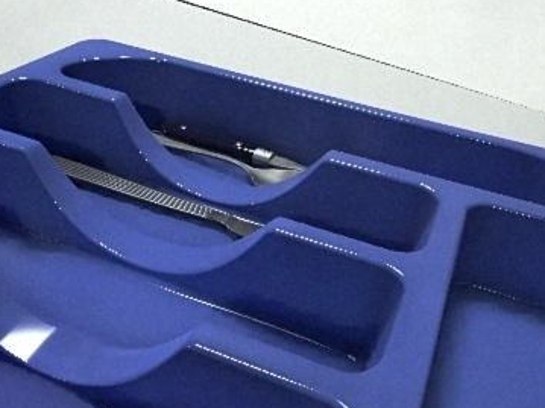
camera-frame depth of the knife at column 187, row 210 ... 28.0 cm.
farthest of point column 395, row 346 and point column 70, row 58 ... Point column 70, row 58.
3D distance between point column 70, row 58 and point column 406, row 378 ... 28.0 cm.
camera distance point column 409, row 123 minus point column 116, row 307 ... 8.7 cm.
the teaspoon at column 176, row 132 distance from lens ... 34.6 cm.
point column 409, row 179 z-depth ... 25.2 cm.
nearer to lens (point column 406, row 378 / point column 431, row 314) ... Point column 406, row 378.
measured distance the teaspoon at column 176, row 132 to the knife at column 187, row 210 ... 8.3 cm.
